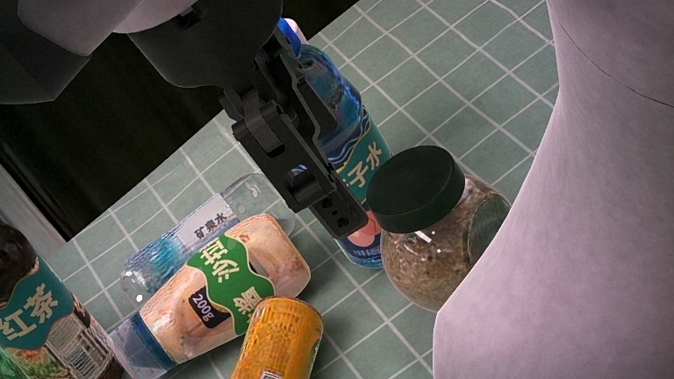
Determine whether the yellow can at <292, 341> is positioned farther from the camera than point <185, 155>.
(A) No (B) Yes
A
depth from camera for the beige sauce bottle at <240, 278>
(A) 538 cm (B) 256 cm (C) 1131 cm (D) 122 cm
D
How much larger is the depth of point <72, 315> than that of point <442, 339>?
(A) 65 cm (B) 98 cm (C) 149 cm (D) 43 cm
A
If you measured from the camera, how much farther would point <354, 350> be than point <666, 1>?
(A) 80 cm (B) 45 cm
A
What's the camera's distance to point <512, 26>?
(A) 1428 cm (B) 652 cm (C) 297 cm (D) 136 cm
D
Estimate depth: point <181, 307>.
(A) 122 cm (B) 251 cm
A
